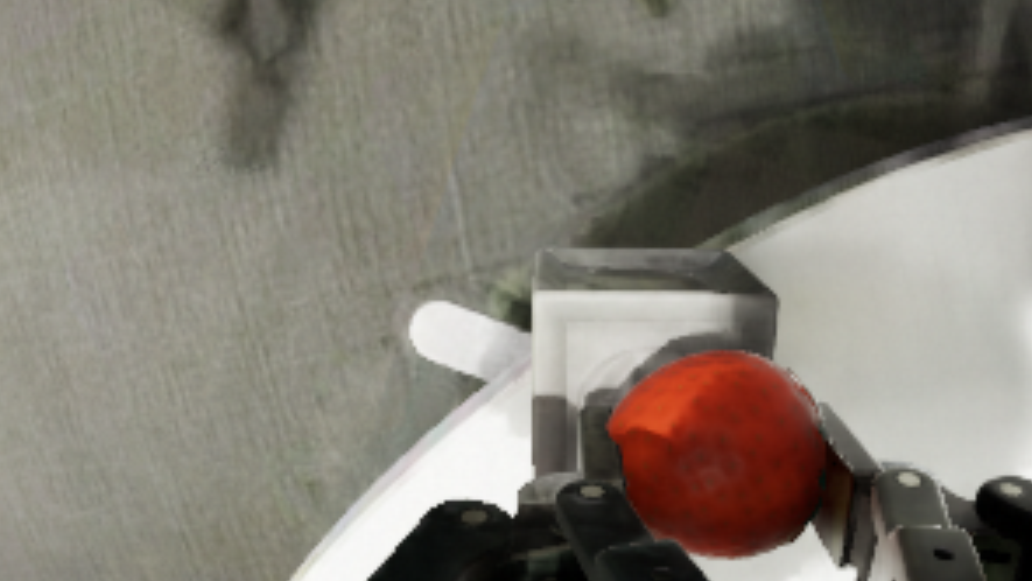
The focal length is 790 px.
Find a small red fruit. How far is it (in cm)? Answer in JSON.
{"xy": [697, 439], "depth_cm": 14.1}
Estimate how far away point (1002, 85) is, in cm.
89.0
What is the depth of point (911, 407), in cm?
23.9
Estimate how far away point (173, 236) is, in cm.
93.7
